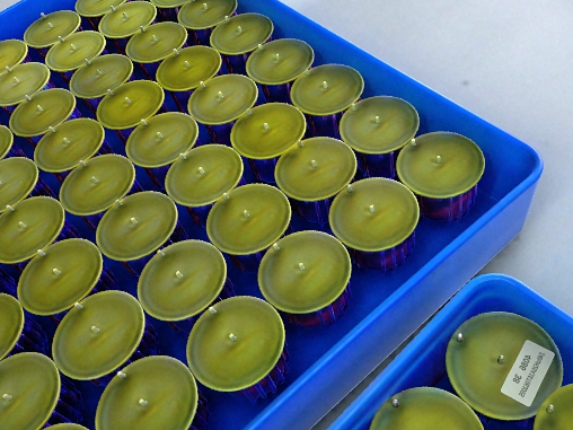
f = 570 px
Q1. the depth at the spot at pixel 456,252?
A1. Approximately 19.6 centimeters.

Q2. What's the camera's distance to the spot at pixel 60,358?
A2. Approximately 21.6 centimeters.

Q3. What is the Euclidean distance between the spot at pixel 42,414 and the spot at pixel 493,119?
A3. Approximately 23.3 centimeters.

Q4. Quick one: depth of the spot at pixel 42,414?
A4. Approximately 20.4 centimeters.

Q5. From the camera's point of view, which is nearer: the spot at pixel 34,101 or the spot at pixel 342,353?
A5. The spot at pixel 342,353.

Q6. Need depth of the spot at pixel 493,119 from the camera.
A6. Approximately 27.7 centimeters.

